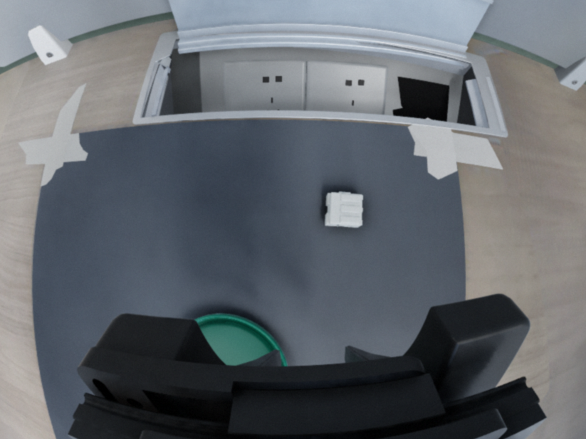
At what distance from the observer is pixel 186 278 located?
7.88 inches

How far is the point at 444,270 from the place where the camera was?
0.200m

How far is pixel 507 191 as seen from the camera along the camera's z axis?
210mm

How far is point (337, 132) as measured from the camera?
21.7 cm

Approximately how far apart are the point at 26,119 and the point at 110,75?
0.140 metres

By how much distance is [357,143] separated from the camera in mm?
216

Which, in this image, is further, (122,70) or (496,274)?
(122,70)

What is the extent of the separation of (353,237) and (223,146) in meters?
0.122

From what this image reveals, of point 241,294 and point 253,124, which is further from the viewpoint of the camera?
point 253,124

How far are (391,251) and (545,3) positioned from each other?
305mm

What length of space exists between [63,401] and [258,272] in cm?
25.7

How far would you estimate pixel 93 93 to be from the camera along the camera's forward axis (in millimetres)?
229

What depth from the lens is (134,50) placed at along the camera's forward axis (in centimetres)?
23.6

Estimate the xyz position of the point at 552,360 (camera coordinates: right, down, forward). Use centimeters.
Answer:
(26.7, 15.4, 18.2)

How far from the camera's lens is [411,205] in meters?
0.208

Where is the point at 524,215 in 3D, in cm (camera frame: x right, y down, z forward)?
(21.8, -0.1, 20.7)

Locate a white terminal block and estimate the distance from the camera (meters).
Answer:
[345, 206], 0.195 meters
